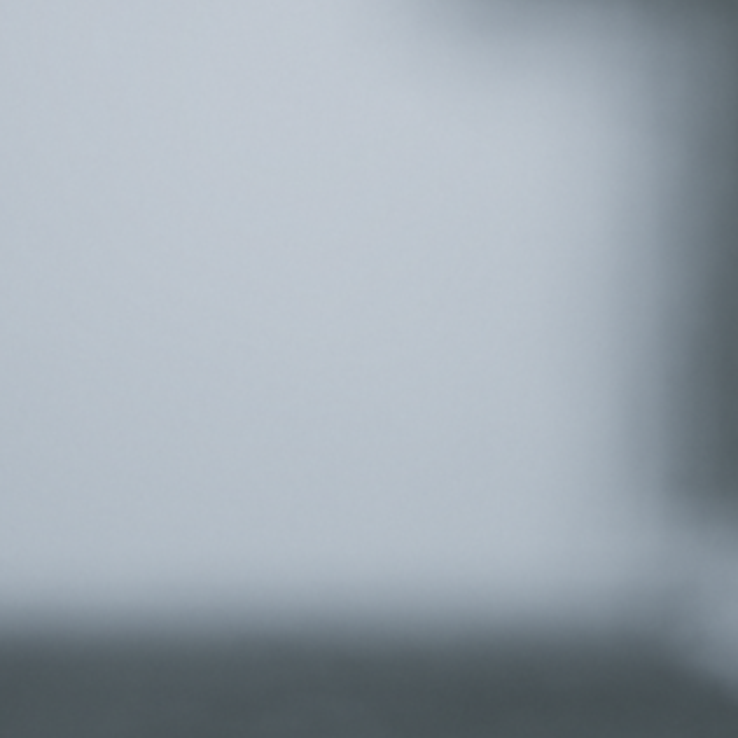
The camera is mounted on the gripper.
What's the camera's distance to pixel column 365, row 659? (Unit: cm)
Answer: 12 centimetres
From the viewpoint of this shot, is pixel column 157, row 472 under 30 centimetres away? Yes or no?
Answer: Yes
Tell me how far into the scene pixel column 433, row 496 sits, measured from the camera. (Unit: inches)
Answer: 5 inches
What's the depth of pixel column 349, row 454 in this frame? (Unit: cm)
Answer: 11 centimetres
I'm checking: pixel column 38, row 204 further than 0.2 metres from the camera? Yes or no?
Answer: No
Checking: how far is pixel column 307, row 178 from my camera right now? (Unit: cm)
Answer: 11 centimetres
